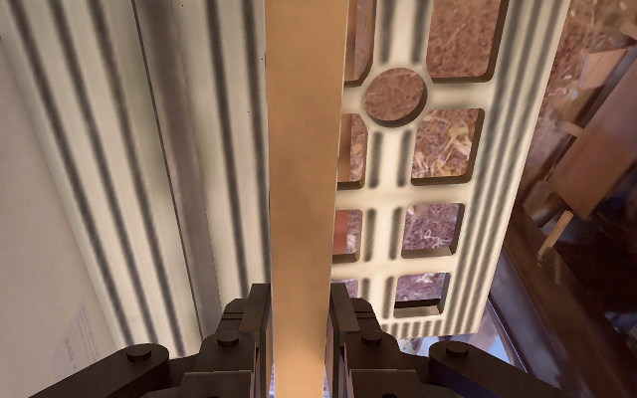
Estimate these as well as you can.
1. Compare the spot at column 332, row 277 with the spot at column 336, row 130: which one is closer to the camera?
the spot at column 336, row 130
2. Give me the direct distance from the spot at column 453, row 381 to the spot at column 511, row 152.
approximately 209 millimeters
3. Tell me the distance from the viewpoint to the spot at column 511, row 152.
approximately 282 millimeters
4. The spot at column 453, row 381 is how far from the camera?
approximately 101 millimeters
5. How far into the scene is the spot at column 202, row 141, counting from the camera?
approximately 258 millimeters
